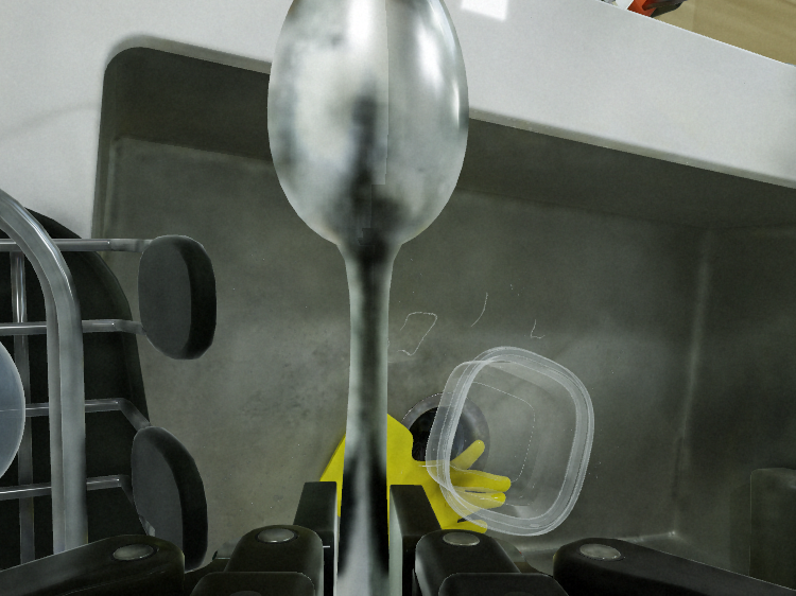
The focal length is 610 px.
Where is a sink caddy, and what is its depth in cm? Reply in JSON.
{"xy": [768, 486], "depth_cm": 62.1}
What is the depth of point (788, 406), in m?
0.662
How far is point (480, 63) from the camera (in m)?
0.350
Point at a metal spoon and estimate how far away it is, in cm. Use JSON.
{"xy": [395, 165], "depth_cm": 10.8}
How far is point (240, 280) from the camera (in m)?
0.543
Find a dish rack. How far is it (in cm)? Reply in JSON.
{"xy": [174, 471], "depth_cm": 16.8}
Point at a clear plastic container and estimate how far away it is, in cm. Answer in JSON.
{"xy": [496, 427], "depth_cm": 65.5}
